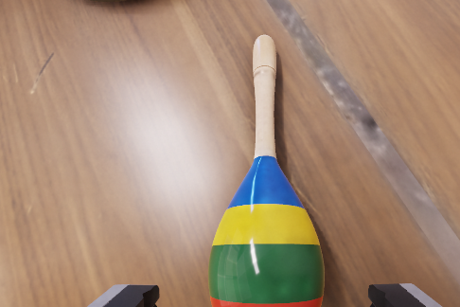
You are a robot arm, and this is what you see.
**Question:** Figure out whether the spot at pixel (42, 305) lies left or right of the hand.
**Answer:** left

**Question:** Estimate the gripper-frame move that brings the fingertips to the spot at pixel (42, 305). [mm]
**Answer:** left: 130 mm; down: 32 mm; forward: 48 mm

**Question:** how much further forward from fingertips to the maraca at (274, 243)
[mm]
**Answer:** 6 mm

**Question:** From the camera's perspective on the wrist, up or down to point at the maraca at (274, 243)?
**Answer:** up

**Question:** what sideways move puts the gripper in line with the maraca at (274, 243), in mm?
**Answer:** right: 4 mm

